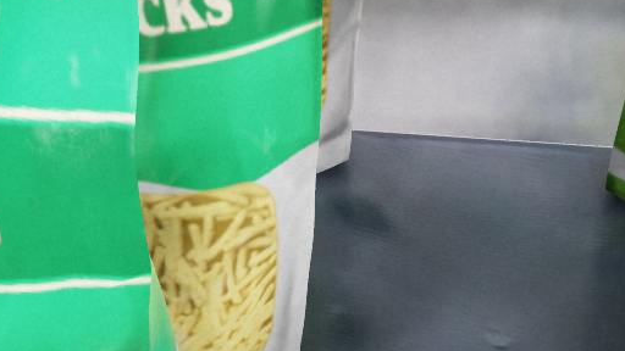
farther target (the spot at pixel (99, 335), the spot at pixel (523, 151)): The spot at pixel (523, 151).
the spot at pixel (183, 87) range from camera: 28 centimeters.
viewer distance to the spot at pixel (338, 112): 52 centimeters.
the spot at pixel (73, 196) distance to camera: 17 centimeters.
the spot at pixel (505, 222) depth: 50 centimeters.
